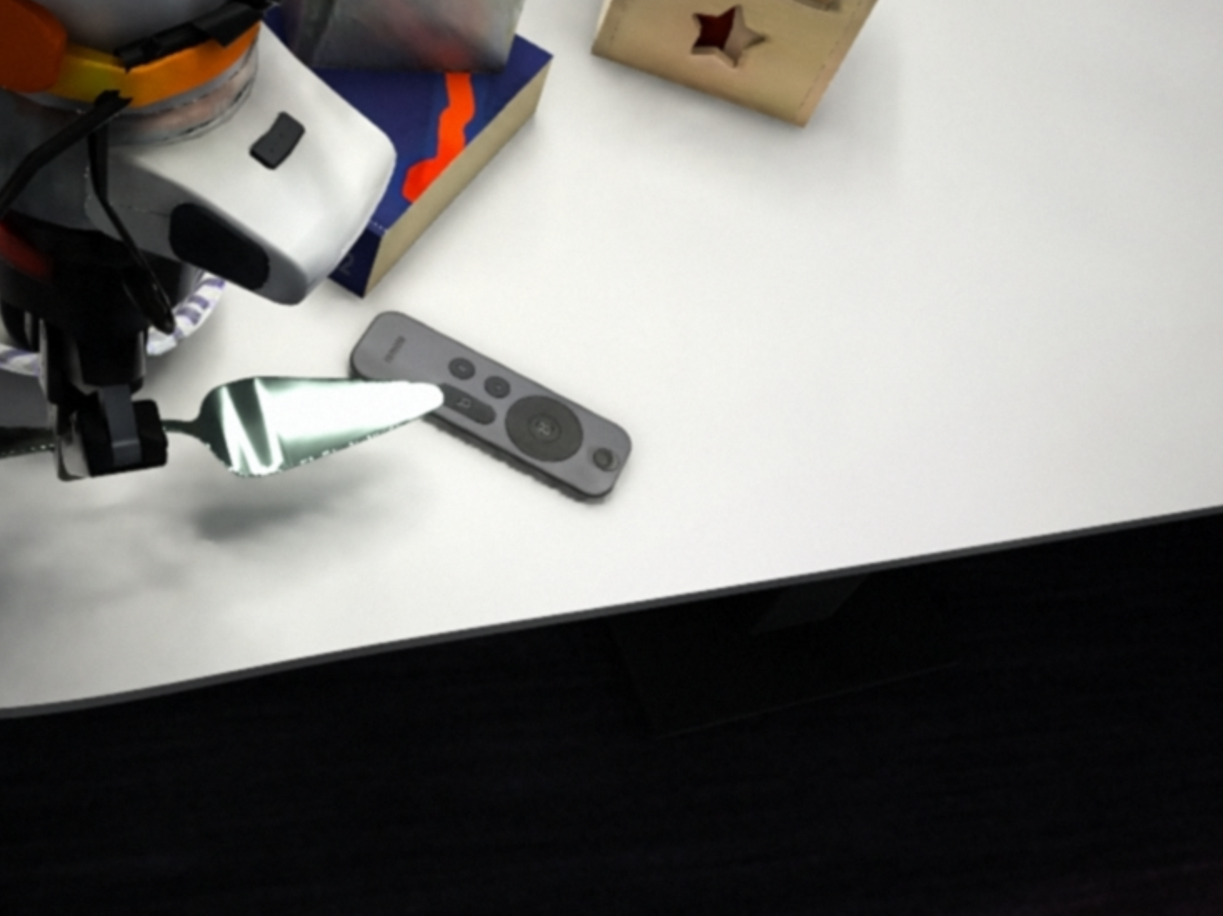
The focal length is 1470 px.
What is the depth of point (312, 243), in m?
0.411
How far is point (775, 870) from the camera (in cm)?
146.9
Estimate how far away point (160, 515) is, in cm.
63.8
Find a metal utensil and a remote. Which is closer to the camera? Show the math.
Metal utensil: at (305, 432), depth ≈ 61.9 cm
Remote: at (502, 400), depth ≈ 71.0 cm
Comparison: 61.9 < 71.0
Closer: metal utensil
